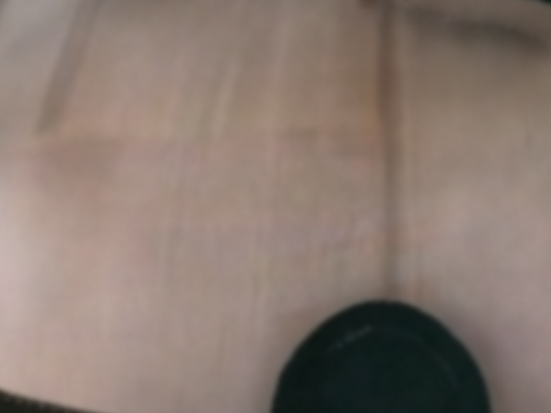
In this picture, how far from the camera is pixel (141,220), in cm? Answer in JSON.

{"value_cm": 13.3}

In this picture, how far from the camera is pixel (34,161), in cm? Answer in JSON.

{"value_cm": 14.5}

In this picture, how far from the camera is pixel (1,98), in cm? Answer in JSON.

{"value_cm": 15.6}

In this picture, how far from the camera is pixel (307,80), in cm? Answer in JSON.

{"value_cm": 13.5}

